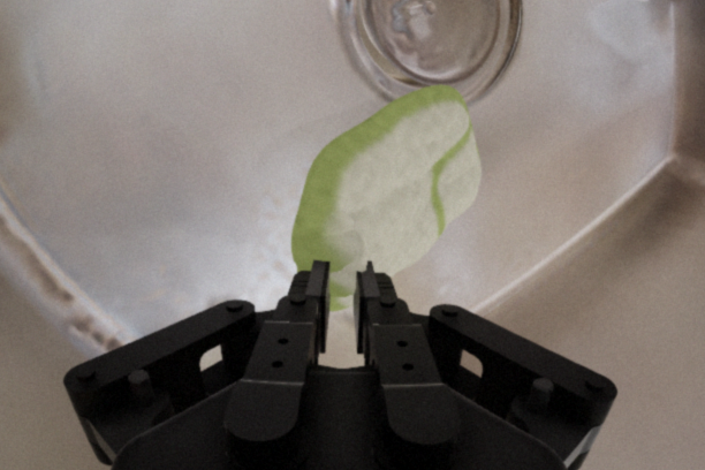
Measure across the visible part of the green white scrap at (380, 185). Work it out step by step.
Real size: about 7.0 cm
Edge pixels: (343, 132), (426, 252)
Size in pixels = sqrt((426 - 343)^2 + (252 - 132)^2) = 146 px
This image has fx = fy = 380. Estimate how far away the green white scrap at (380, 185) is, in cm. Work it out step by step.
Depth = focal length * real size / size in pixels = 380 * 7.0 / 146 = 18.2 cm
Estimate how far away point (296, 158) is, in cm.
17.4
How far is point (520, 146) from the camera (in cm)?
21.9
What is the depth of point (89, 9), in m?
0.106
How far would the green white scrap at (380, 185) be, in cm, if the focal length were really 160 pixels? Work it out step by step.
Depth = focal length * real size / size in pixels = 160 * 7.0 / 146 = 7.7 cm
